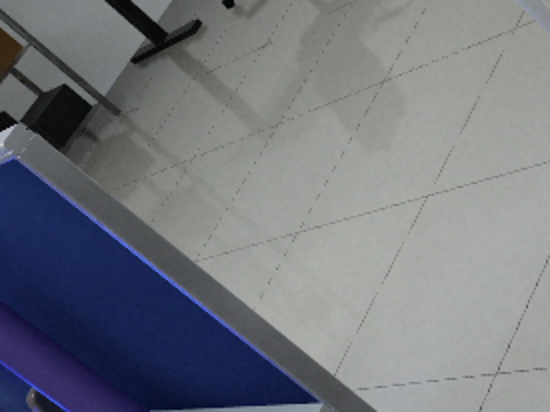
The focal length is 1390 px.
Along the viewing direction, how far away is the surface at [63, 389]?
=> about 5.6 feet
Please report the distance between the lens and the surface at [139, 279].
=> about 4.9 feet
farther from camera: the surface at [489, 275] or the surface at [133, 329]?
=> the surface at [489, 275]
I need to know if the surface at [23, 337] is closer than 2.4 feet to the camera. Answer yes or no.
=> no
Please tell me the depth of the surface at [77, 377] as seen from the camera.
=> about 5.6 feet
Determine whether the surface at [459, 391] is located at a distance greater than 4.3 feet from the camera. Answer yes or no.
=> yes
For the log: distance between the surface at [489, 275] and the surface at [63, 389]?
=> about 4.8 feet
